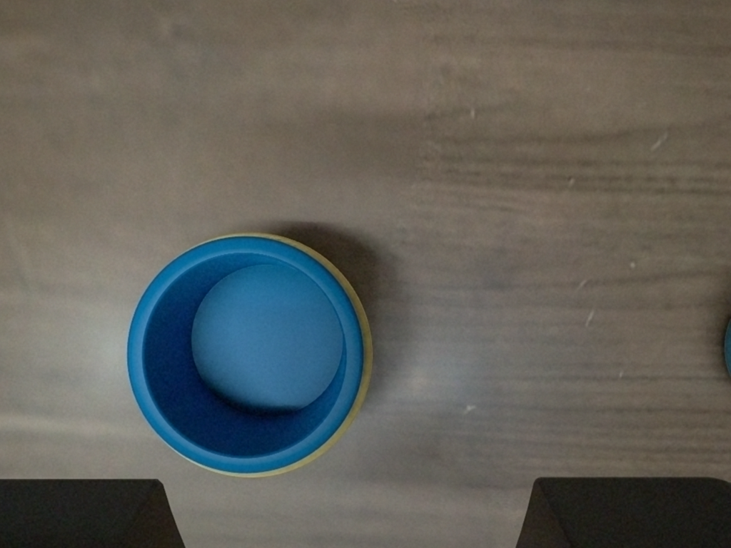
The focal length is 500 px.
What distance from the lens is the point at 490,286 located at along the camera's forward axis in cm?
22.2

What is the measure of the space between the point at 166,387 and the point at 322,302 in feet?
0.223

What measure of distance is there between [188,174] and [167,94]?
0.037m

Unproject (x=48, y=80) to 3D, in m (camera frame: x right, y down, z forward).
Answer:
(-0.142, -0.086, 0.223)

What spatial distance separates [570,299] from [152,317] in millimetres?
172

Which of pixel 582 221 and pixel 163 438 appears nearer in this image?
pixel 163 438

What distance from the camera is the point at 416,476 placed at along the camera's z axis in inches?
8.71

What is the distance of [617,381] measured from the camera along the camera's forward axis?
22.1cm

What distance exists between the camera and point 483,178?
0.222m

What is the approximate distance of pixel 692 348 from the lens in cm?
22.1

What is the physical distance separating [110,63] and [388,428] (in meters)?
0.205

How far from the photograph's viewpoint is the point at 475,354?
221 millimetres

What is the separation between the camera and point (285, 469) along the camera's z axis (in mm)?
175

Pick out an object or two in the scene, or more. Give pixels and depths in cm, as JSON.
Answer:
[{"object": "blue cup", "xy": [271, 332], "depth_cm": 21.0}]

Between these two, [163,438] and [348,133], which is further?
[348,133]

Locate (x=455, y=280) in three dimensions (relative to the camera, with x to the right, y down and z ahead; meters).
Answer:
(0.040, 0.003, 0.222)

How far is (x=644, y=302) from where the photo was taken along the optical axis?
221mm
